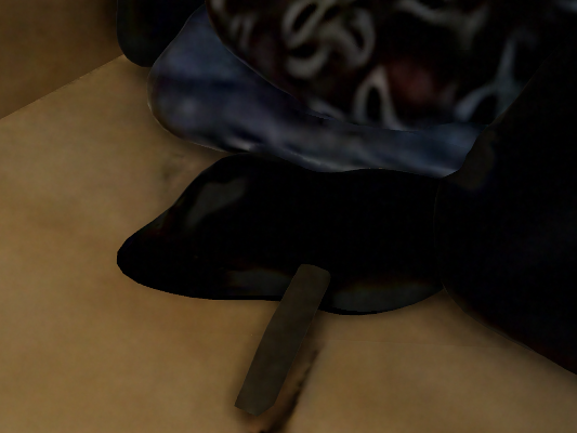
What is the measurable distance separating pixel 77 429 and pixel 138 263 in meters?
0.10

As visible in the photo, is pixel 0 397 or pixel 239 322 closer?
pixel 0 397

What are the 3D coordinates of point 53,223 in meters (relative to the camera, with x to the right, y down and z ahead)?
(-0.128, 0.004, 0.424)

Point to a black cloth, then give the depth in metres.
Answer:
[300,214], 0.427 metres

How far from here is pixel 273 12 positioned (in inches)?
17.63

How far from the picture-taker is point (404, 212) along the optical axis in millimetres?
426

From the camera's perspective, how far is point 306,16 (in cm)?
43.5

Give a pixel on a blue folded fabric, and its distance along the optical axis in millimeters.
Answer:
[185, 101], 485 millimeters

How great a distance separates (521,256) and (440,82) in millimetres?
95

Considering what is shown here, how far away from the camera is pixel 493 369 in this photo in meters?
0.39

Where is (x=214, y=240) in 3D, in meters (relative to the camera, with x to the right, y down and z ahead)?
(-0.040, 0.013, 0.424)

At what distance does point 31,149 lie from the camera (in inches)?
18.62

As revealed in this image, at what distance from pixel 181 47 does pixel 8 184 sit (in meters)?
0.14

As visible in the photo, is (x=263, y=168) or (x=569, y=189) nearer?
(x=569, y=189)

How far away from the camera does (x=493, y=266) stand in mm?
383

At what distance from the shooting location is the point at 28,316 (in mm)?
370

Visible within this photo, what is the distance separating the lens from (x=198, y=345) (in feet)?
1.22

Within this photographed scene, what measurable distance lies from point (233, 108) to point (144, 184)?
2.72 inches

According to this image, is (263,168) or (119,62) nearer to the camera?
(263,168)
